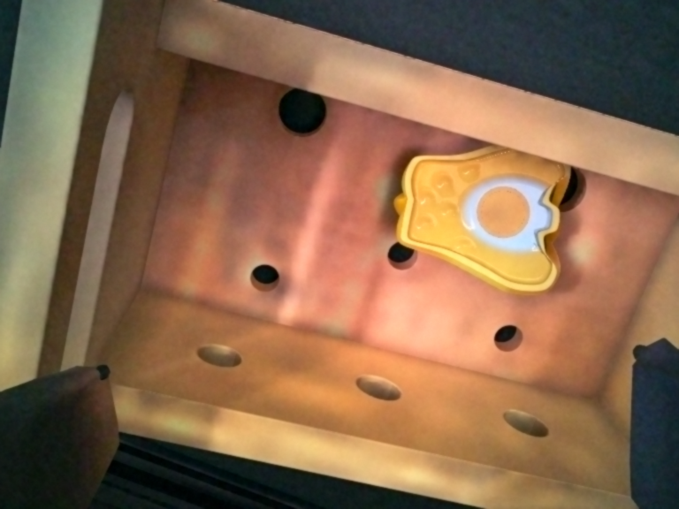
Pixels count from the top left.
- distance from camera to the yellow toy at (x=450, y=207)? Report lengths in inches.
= 9.5
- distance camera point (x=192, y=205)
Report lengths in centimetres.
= 25.6
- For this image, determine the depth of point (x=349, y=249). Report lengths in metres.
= 0.264
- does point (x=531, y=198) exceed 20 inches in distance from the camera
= no
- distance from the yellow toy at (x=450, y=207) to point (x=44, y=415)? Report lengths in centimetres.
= 18.0
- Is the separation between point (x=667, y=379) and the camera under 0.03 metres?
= no
